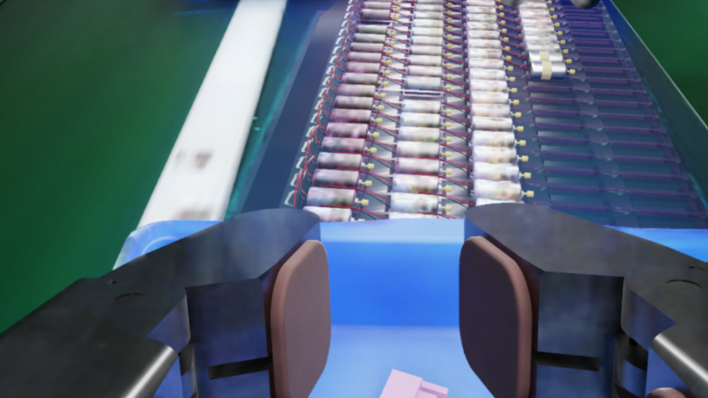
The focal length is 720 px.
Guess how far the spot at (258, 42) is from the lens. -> 23.0 in
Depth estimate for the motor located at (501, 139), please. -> 15.7 in
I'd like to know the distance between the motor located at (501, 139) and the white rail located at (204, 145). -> 7.2 in
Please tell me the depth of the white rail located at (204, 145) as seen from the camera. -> 17.7 in
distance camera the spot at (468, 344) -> 6.1 in
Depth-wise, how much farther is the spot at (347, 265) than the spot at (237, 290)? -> 7.0 in
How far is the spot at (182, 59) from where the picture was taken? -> 22.2 in
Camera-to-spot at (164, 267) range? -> 5.2 in
